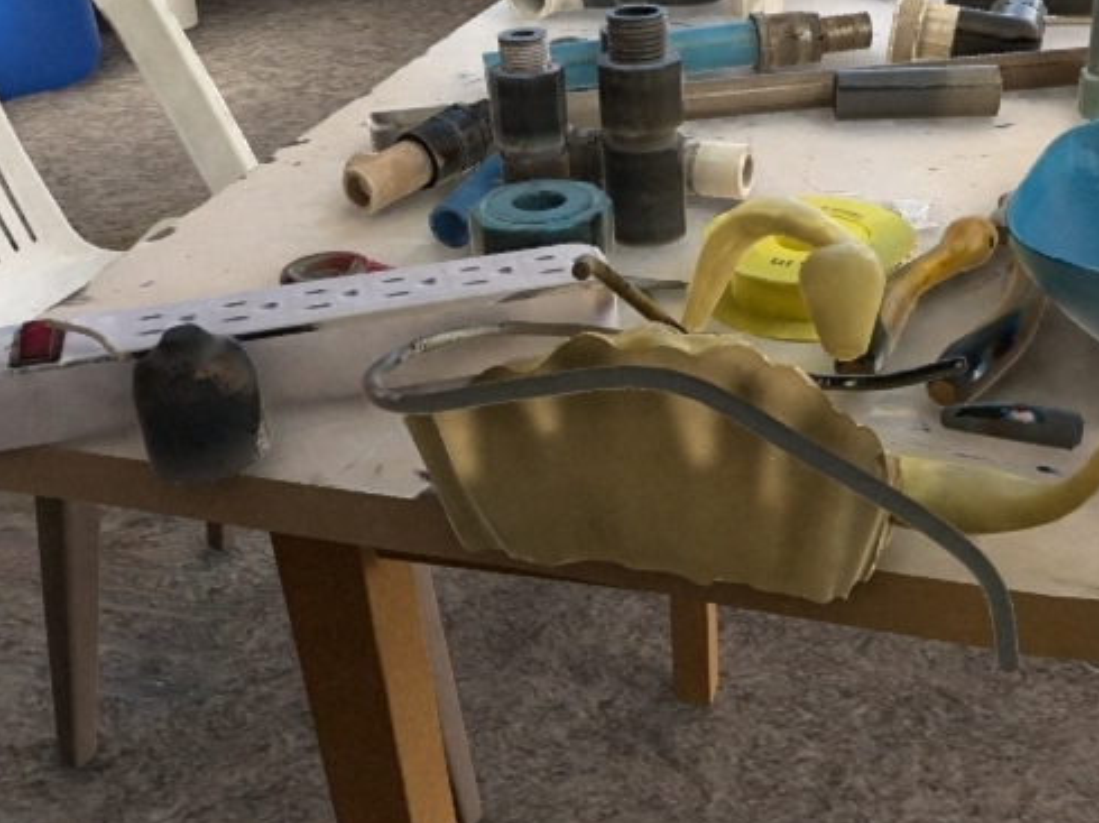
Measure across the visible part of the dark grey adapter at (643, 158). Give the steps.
Physical size ~ 10.3 cm
Edges: (635, 4), (649, 248)
Apparent size = sqrt((649 - 635)**2 + (248 - 4)**2) = 244 px
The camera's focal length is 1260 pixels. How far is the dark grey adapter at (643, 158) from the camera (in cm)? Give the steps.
Depth = focal length * physical size / apparent size = 1260 * 10.3 / 244 = 53.2 cm
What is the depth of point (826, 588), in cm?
33.7
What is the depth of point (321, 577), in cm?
50.5
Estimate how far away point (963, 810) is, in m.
1.197
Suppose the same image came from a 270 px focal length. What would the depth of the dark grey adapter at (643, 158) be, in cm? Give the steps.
Depth = focal length * physical size / apparent size = 270 * 10.3 / 244 = 11.4 cm
